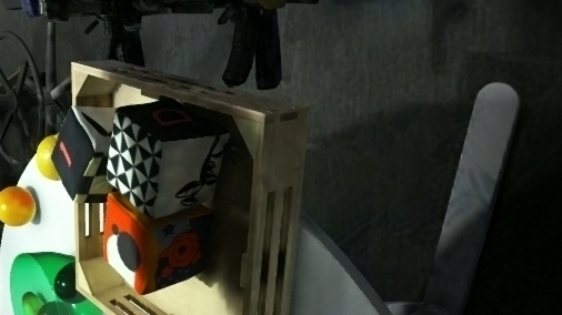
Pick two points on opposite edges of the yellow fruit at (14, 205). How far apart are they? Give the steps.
Real size ≈ 6.0 cm
Edges: (14, 186), (14, 225)
Size in the image = 225 − 186 = 39 px
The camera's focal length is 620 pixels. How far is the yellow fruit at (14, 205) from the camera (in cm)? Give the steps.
Depth = focal length × real size / size in the image = 620 × 6.0 / 39 = 95.4 cm
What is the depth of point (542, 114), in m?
1.07
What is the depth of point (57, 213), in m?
0.90
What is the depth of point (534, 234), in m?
1.11
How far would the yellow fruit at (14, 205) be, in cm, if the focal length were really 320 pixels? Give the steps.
Depth = focal length × real size / size in the image = 320 × 6.0 / 39 = 49.2 cm
